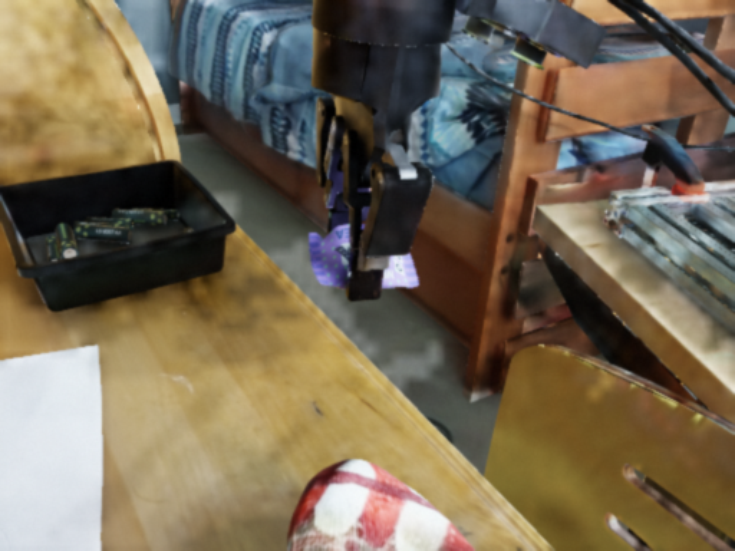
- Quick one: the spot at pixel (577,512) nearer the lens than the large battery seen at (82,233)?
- yep
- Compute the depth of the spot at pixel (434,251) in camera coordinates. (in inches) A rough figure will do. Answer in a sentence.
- Seen from the camera, the spot at pixel (434,251) lies at a depth of 70 inches.
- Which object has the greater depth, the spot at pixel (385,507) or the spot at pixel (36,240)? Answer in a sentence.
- Checking the spot at pixel (385,507) against the spot at pixel (36,240), the farther from the camera turns out to be the spot at pixel (36,240).
